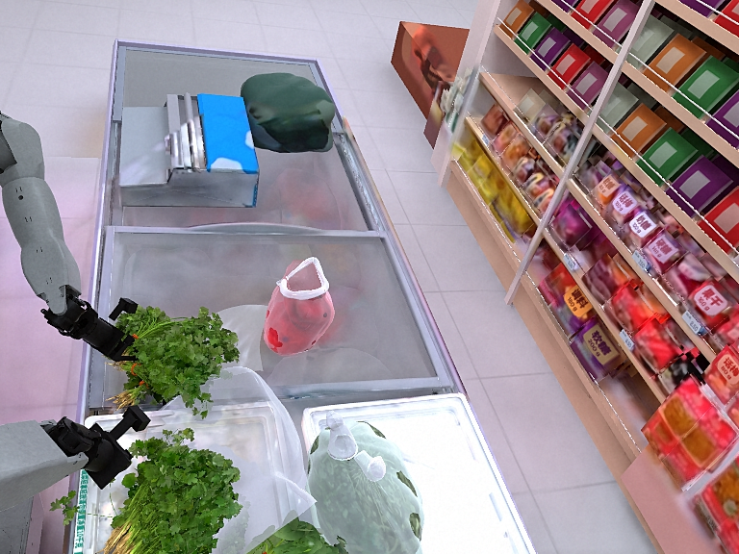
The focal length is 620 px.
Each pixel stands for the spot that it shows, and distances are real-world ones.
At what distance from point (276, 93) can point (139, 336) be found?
1254mm

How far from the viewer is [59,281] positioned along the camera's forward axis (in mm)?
1336

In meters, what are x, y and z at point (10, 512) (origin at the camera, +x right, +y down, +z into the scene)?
(-1.073, 0.703, 1.864)

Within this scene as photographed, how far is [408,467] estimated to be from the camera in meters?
1.51

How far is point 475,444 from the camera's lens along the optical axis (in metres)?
1.58

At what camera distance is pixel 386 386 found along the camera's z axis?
5.559 ft

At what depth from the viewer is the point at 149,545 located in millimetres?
1222

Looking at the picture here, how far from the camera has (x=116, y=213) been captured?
6.713 ft

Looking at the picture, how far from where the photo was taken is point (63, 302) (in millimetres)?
1325

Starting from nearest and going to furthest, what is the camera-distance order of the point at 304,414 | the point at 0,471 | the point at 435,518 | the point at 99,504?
the point at 0,471 → the point at 99,504 → the point at 435,518 → the point at 304,414

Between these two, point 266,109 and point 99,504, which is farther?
point 266,109

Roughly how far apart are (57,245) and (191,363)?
1.310 ft

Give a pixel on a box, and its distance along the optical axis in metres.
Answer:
[168, 164], 2.121 metres

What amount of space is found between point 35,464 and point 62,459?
5.2 cm

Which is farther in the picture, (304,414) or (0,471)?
(304,414)

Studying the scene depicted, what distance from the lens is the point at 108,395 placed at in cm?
150.1

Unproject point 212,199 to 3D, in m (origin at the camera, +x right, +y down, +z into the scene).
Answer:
(-0.538, -0.265, 2.134)

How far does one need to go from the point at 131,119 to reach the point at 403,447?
158.8 centimetres
